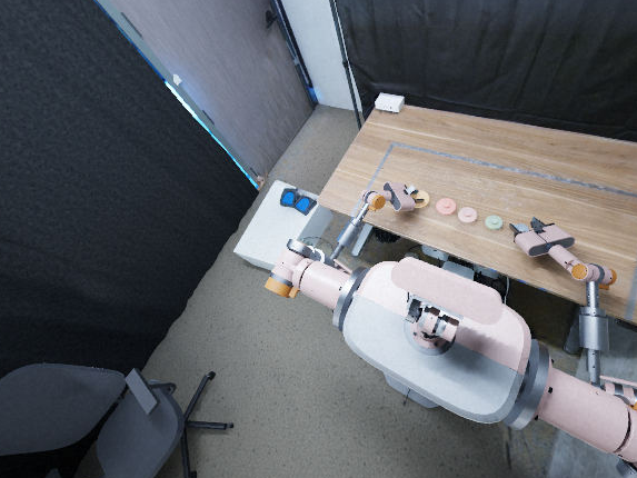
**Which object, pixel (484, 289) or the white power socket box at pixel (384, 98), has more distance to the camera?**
The white power socket box at pixel (384, 98) is further away.

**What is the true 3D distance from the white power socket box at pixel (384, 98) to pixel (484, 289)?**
I'd say 146 cm.

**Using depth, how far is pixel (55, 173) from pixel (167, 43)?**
Roughly 97 cm.

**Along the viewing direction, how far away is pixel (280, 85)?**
About 258 cm from the camera.

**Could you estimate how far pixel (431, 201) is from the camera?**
Pixel (431, 201) sits about 127 cm away.

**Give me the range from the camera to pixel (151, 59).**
It's 168 cm away.

